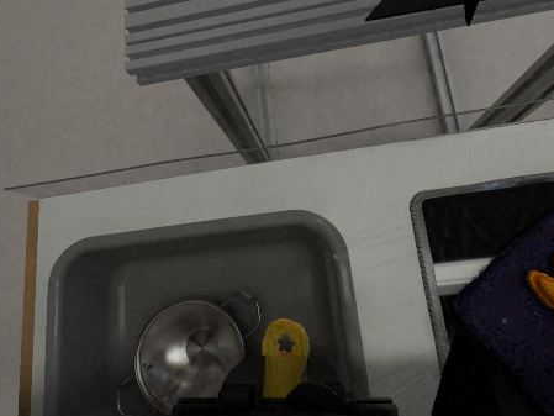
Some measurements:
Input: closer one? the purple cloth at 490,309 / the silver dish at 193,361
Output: purple cloth
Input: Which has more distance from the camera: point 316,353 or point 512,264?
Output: point 316,353
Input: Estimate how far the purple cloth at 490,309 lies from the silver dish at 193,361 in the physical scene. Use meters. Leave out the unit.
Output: 0.246
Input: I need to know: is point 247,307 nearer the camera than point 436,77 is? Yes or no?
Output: yes
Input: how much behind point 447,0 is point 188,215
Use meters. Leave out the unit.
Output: 0.058
